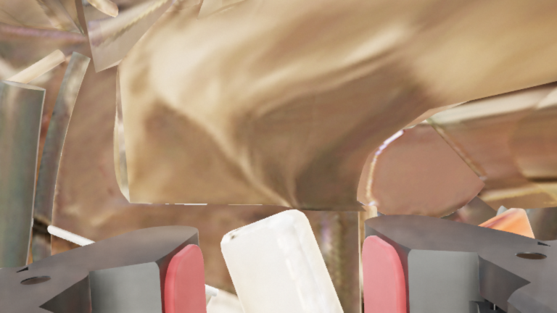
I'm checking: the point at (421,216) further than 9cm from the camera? yes
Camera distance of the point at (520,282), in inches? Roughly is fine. Around 3in.
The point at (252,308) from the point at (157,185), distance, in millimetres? The distance is about 51mm.
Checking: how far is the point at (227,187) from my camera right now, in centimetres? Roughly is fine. I'd say 15cm.
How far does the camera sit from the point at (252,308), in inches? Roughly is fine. I'd estimate 6in.
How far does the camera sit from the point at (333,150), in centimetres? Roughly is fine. That's 15cm.
